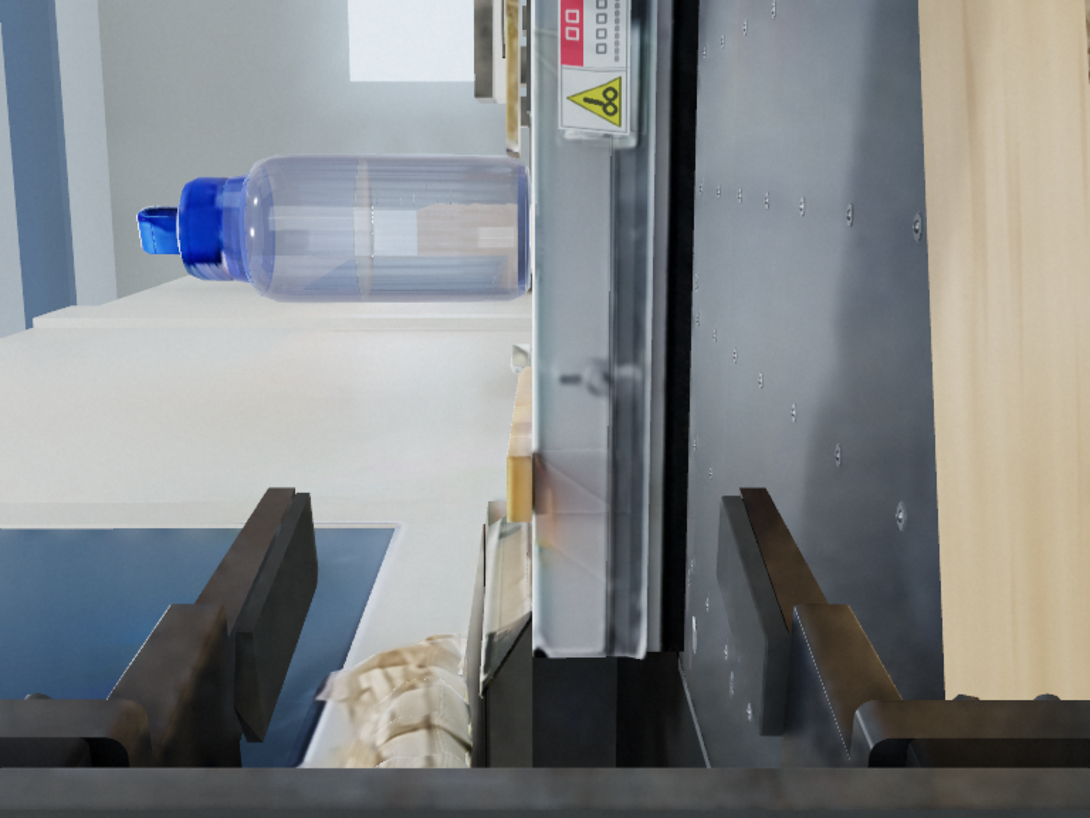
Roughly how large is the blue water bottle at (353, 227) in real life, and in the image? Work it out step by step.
True size ~ 20.5 cm
Edges: (221, 227), (530, 227)
Size in the image = 530 - 221 = 309 px
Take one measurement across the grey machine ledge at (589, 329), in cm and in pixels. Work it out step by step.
True size ~ 10.7 cm
Edges: (532, 329), (691, 329)
Size in the image = 691 - 532 = 159 px
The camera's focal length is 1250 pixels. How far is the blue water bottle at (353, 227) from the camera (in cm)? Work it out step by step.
Distance from the camera = focal length * true size / size in the image = 1250 * 20.5 / 309 = 82.9 cm
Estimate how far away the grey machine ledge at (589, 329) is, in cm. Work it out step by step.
Distance from the camera = focal length * true size / size in the image = 1250 * 10.7 / 159 = 84.1 cm
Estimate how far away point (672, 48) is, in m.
0.804
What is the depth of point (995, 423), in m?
0.264
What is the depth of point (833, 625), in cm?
14.5
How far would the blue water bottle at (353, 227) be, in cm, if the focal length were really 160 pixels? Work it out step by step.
Distance from the camera = focal length * true size / size in the image = 160 * 20.5 / 309 = 10.6 cm
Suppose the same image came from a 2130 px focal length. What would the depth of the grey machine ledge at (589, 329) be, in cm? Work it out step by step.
Distance from the camera = focal length * true size / size in the image = 2130 * 10.7 / 159 = 143.3 cm
